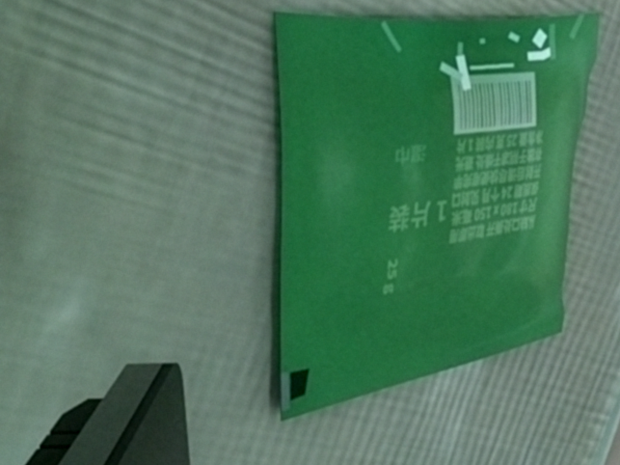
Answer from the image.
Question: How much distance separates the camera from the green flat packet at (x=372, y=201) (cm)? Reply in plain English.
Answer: Roughly 23.0 cm.

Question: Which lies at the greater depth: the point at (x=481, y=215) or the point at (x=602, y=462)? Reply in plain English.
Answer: It's the point at (x=602, y=462).

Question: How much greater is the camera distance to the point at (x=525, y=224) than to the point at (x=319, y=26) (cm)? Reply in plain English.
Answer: 4.3 cm behind.

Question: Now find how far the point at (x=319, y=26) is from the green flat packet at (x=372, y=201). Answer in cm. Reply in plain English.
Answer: It comes to 3.8 cm.

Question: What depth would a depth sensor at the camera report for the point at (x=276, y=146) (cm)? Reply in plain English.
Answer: Roughly 22.2 cm from the viewpoint.

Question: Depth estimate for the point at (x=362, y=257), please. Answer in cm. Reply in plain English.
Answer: Roughly 23.3 cm.

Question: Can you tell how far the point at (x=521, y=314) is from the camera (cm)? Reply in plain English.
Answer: 27.3 cm from the camera.

